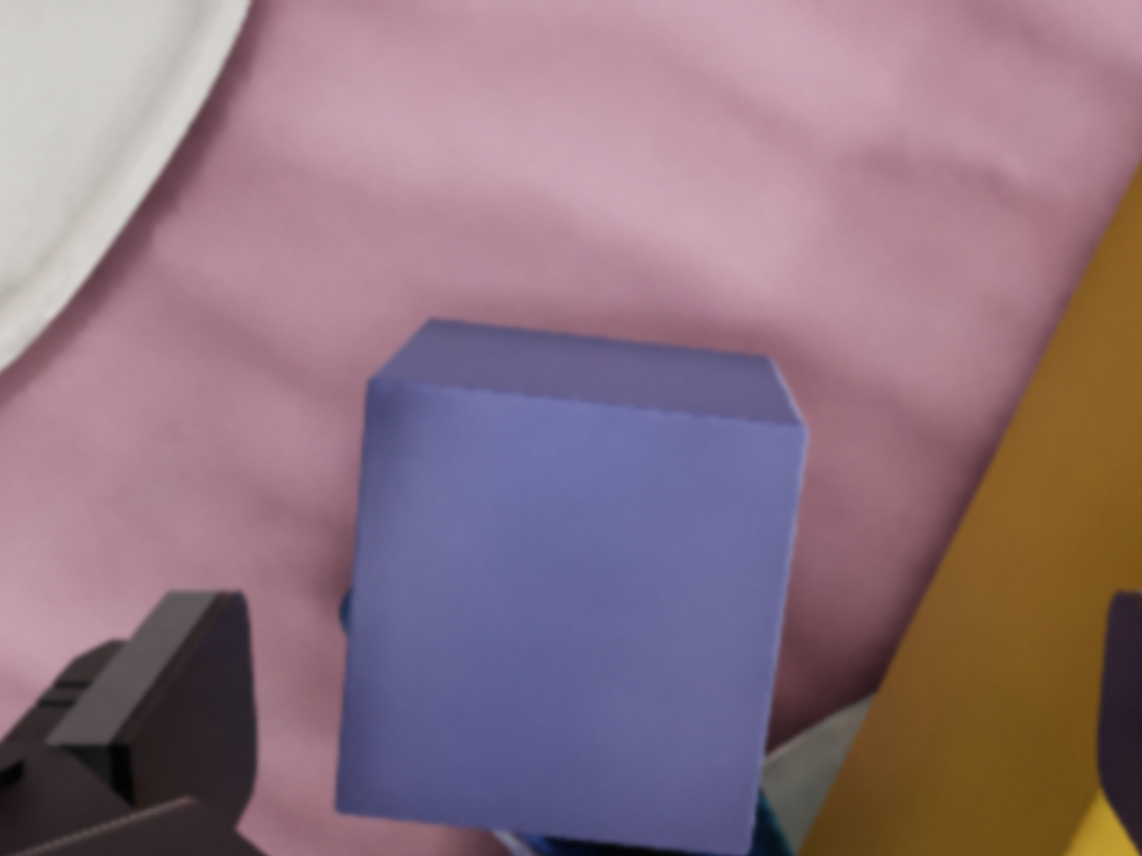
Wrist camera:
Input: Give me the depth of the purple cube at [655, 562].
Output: Approximately 24.0 cm
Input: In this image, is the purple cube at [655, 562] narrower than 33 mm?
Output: No
